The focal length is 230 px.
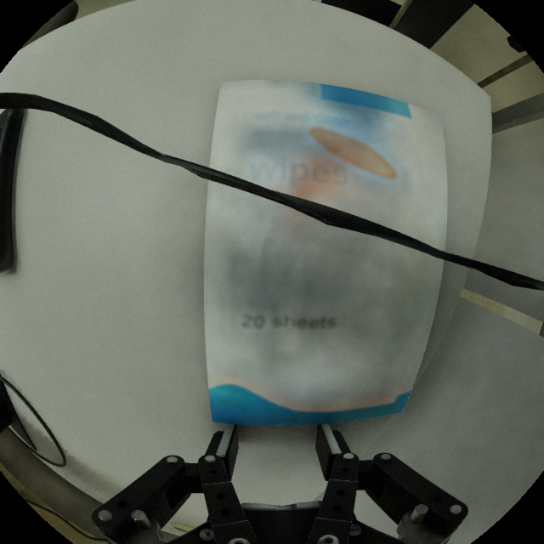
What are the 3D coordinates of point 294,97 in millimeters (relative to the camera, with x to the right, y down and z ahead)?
(11, -82, 87)

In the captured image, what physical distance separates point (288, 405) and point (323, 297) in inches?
2.67

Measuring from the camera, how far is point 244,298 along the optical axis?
0.337 ft

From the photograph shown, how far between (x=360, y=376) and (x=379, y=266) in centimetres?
6.1

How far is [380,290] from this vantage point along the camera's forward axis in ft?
0.334

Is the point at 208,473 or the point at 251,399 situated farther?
the point at 251,399

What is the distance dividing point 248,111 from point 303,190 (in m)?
0.046

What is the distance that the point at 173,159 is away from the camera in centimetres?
4.1

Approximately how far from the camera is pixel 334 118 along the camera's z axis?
8.7cm

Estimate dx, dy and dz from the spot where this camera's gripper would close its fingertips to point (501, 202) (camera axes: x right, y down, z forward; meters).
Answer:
(0.206, -0.172, 0.002)

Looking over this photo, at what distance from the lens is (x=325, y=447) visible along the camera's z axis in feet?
0.329

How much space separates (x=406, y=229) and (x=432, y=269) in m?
0.029

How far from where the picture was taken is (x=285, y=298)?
103 mm

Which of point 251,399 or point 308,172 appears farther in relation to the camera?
point 251,399

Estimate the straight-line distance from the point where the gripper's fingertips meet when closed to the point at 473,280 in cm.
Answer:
18.3

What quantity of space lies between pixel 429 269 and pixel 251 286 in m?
0.092

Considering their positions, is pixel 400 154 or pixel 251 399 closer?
pixel 400 154

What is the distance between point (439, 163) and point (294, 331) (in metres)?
0.117

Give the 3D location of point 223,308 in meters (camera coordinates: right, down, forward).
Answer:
(-0.023, 0.017, 0.107)

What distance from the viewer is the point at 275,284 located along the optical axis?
10.1cm

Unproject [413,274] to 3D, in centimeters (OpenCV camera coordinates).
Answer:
(7.0, 0.1, 10.0)

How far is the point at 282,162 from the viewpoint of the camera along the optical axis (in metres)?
0.091

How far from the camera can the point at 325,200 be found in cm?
9.4

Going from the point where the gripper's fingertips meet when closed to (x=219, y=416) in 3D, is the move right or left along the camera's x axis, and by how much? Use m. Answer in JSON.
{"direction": "left", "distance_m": 0.036}
